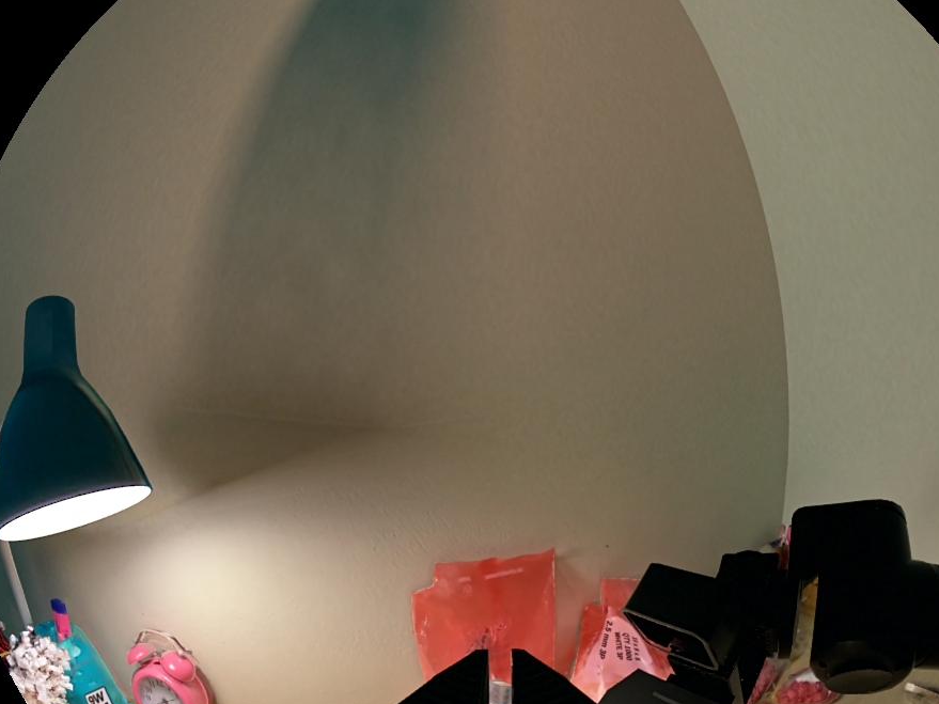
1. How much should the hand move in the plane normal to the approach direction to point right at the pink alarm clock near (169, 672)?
32 centimetres to the left / 15 centimetres down.
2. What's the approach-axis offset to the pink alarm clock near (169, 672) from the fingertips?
10 centimetres.
